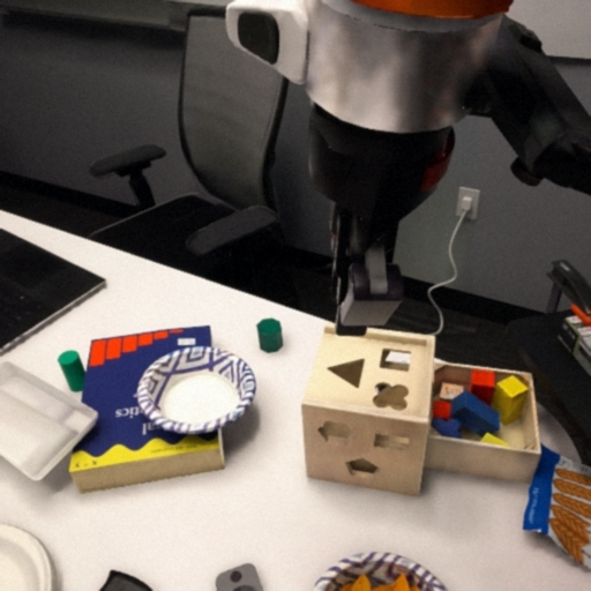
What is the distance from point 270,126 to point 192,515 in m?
1.137

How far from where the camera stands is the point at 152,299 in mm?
1033

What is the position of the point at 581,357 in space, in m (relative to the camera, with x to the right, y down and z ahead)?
(0.358, 0.077, 0.726)

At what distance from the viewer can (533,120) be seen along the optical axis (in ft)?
0.877

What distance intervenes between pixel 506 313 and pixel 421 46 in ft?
6.356

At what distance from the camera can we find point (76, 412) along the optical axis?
77.2 centimetres

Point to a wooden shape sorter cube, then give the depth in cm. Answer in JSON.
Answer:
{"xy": [341, 425], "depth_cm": 77.3}

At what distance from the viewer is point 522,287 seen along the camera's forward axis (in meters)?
1.950

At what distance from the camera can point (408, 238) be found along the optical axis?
6.776 ft

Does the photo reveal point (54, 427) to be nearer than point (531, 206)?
Yes

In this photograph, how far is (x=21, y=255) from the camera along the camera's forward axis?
3.743 feet

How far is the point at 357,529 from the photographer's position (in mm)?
673

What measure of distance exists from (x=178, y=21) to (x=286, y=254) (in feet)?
3.114

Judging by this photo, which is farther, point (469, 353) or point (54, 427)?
point (469, 353)

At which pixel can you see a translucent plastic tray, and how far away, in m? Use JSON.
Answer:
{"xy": [54, 419], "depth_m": 0.774}

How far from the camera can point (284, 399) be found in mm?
833

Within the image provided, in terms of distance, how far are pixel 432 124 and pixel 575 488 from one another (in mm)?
578

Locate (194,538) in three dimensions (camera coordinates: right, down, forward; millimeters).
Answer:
(-117, 282, 674)

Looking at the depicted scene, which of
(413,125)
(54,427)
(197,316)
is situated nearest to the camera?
(413,125)

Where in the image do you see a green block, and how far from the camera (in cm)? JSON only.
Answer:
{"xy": [272, 338], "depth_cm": 89.2}

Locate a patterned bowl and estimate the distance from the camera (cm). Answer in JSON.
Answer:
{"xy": [210, 380], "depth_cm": 81.0}
